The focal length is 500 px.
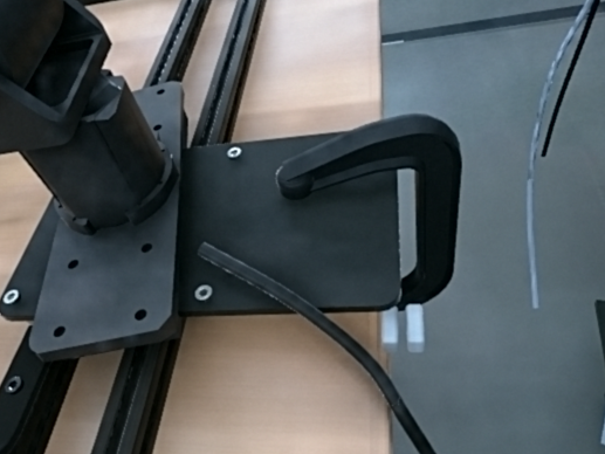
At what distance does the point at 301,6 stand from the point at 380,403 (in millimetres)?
382

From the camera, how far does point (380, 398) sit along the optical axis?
0.222 metres

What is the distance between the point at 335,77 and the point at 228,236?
18.3 centimetres

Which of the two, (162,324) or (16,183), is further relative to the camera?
(16,183)

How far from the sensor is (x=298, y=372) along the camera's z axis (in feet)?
0.776

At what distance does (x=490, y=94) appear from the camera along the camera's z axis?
1.693 meters

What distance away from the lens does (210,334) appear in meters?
0.259

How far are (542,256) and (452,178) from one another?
109.5 cm

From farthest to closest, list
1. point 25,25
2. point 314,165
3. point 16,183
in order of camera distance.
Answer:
point 16,183, point 314,165, point 25,25

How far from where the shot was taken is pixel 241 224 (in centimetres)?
27.2

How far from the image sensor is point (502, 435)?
99.4cm

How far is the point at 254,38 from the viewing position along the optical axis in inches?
17.43

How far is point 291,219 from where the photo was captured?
0.878 feet

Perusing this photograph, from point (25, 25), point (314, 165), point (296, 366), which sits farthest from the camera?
point (314, 165)

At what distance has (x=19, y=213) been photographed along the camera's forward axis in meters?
0.353

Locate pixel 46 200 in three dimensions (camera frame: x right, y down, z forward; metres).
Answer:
(-0.187, -0.019, 0.357)

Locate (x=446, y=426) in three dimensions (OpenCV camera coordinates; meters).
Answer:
(0.294, 0.409, 1.022)

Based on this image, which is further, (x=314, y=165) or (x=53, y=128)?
(x=314, y=165)

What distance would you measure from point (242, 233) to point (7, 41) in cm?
13.5

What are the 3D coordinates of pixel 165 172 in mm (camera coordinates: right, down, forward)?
(-75, -30, 271)

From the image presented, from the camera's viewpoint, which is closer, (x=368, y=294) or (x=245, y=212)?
(x=368, y=294)

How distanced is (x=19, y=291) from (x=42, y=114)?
12.0cm

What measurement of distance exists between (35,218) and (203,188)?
14.0 cm
